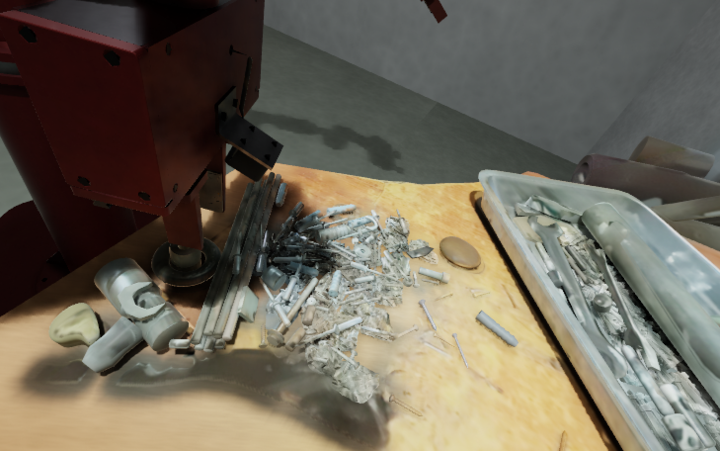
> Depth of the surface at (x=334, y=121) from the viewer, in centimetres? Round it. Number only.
203
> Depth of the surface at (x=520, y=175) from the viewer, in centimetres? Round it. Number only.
46
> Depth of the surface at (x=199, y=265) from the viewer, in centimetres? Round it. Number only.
28
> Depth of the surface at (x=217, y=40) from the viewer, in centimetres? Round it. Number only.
16
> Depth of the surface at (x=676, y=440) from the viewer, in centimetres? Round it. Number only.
27
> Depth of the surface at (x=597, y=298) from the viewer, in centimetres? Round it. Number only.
35
